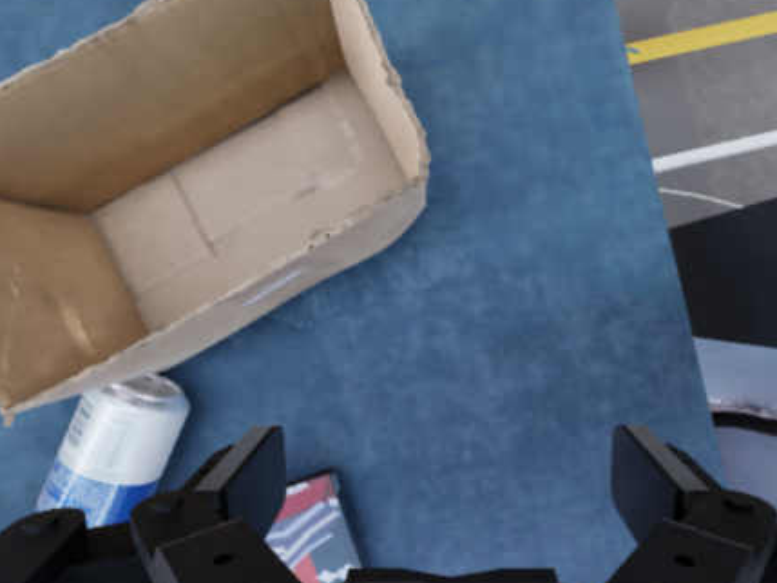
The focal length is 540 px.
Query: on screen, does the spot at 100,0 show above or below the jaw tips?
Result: above
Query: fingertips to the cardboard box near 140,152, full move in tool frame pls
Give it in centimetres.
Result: 19.5 centimetres left, 10.4 centimetres up, 21.4 centimetres forward
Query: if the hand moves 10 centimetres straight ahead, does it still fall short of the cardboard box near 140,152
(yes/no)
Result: yes
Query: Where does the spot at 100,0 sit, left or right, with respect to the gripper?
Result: left
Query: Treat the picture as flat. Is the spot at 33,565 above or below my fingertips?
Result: below
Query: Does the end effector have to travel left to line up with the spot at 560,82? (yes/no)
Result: no
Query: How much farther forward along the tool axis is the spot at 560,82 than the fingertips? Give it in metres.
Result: 0.282 metres
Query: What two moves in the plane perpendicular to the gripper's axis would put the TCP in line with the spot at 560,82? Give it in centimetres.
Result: 8.5 centimetres right, 16.2 centimetres up
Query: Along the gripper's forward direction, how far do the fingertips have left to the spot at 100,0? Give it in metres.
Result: 0.279 metres
